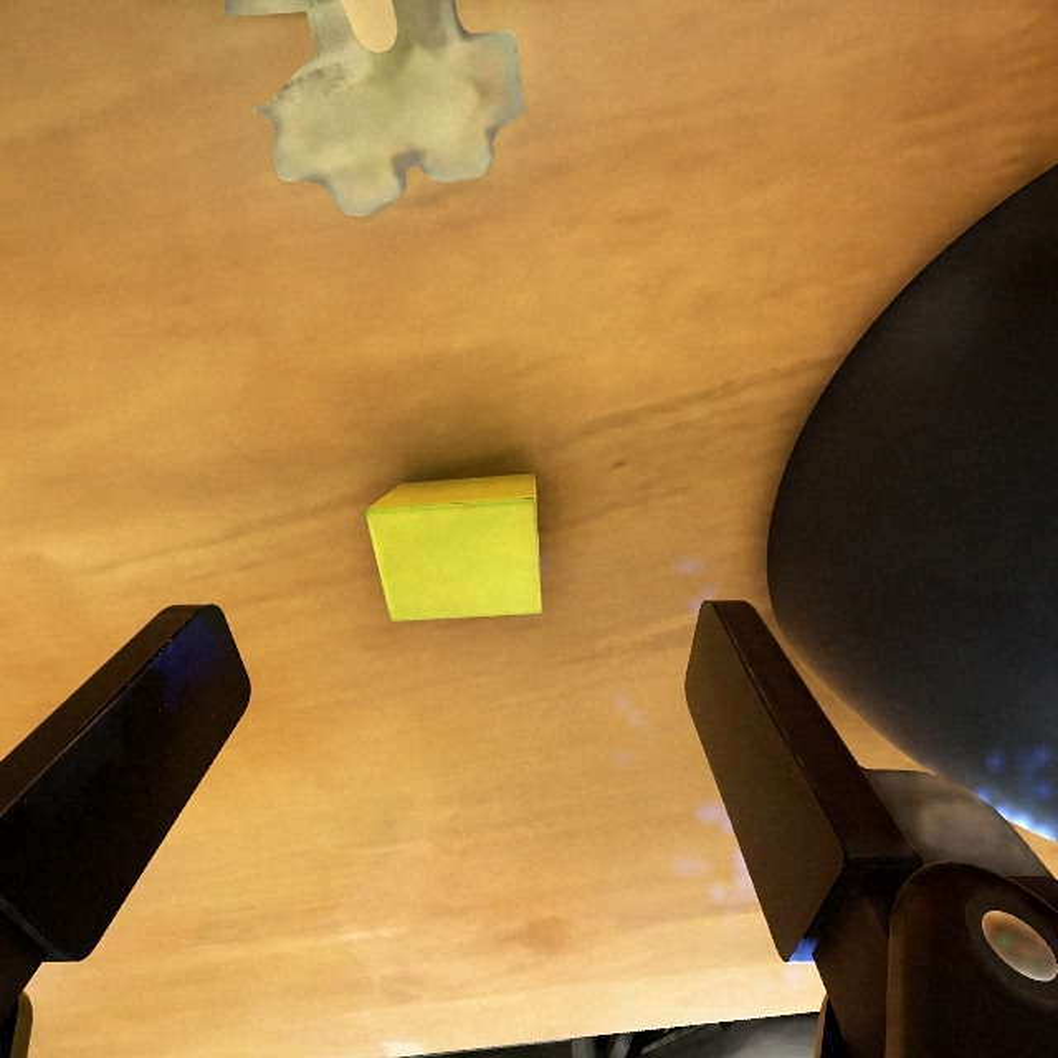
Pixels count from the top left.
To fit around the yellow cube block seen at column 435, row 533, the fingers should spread three centimetres.
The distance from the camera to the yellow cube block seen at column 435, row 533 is ten centimetres.
